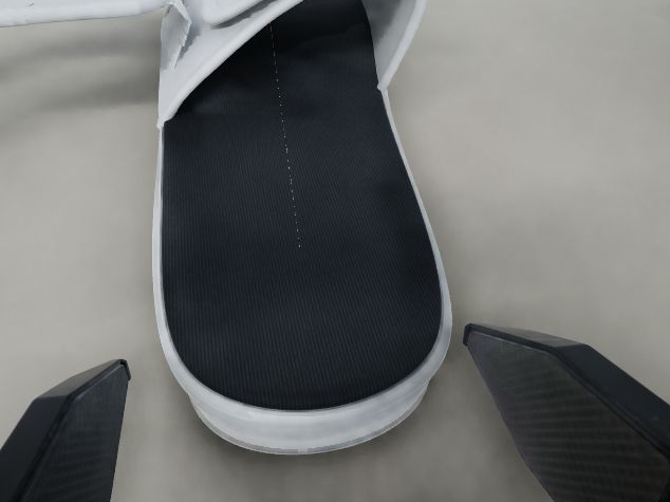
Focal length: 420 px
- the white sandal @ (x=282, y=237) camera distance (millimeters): 117
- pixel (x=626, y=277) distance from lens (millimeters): 158
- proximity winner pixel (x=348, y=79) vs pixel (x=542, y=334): pixel (x=542, y=334)
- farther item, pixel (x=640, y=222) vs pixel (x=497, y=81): pixel (x=497, y=81)
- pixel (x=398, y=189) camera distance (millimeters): 134
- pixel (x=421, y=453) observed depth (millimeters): 113
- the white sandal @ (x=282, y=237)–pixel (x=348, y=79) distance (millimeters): 84
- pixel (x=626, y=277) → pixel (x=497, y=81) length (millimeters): 113
